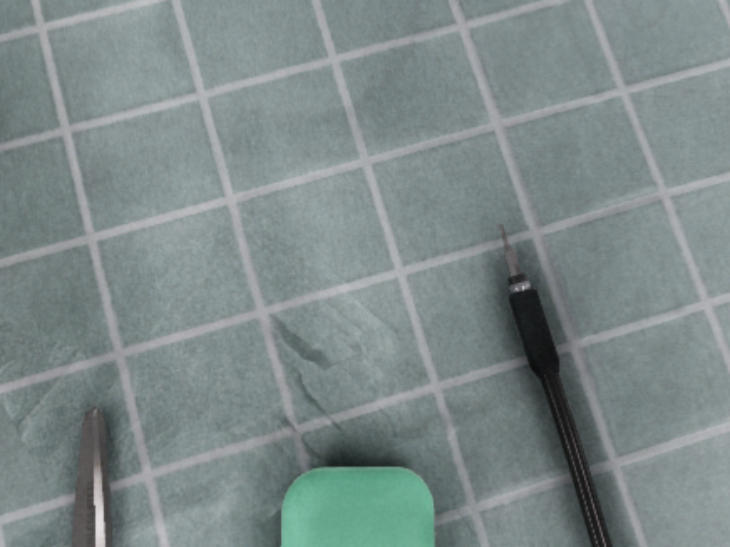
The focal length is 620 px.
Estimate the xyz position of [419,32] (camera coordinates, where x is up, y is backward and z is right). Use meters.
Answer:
(0.084, -0.217, 0.019)

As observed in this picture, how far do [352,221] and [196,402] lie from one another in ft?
0.249

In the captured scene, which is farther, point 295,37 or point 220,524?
point 295,37

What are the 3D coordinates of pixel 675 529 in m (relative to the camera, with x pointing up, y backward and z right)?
(-0.079, -0.189, 0.096)

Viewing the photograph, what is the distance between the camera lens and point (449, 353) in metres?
0.198

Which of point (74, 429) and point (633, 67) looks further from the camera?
point (633, 67)

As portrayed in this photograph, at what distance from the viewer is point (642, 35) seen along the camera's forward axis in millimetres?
217

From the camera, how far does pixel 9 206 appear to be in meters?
0.206

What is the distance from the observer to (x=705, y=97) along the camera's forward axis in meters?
0.213

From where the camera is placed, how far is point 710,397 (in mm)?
195

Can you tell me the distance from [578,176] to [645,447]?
90mm

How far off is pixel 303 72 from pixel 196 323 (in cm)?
9.2

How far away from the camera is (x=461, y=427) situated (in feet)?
0.638

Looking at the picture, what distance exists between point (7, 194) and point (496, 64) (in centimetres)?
17.0

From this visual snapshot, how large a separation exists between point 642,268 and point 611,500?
0.075m

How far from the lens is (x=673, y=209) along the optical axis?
206mm

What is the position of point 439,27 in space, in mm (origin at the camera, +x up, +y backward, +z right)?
(86, -217, 26)

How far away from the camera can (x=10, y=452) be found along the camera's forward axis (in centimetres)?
19.3

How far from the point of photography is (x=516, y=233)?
205mm

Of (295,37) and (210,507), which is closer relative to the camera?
(210,507)

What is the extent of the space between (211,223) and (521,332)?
10.6 cm
